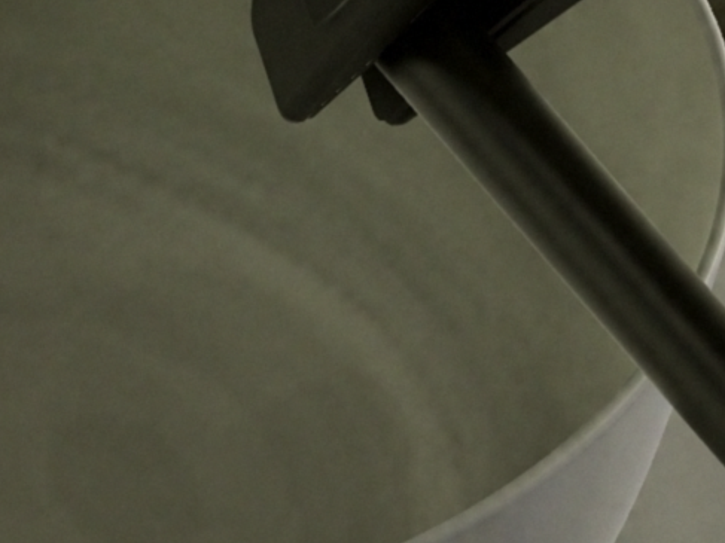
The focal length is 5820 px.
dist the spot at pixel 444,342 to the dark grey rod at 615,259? around 167 millimetres
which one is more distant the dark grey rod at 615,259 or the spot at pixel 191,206 the spot at pixel 191,206
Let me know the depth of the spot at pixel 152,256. around 707 millimetres
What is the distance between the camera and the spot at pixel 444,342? around 691 millimetres
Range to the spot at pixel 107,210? around 711 millimetres
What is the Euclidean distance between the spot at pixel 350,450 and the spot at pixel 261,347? around 21 millimetres
